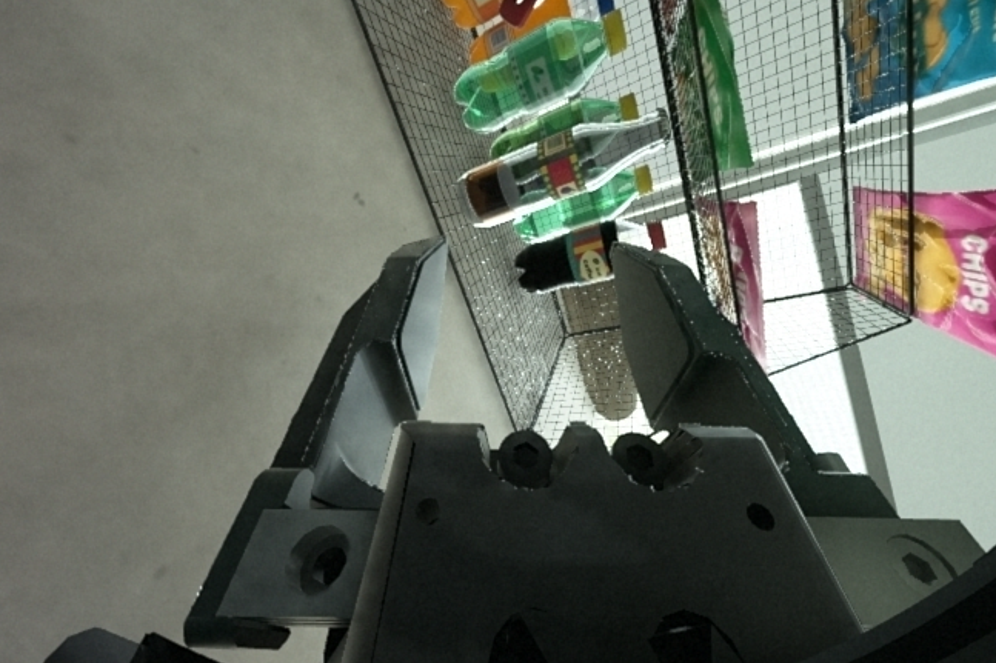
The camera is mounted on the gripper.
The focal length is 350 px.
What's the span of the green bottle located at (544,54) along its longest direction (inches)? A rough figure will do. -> 5
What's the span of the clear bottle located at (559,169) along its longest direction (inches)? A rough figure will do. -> 7
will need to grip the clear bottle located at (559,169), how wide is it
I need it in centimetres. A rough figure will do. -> 5
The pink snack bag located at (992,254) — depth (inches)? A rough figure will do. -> 10
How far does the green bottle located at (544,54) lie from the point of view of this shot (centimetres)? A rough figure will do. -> 31
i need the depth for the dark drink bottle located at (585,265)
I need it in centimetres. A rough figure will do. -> 38
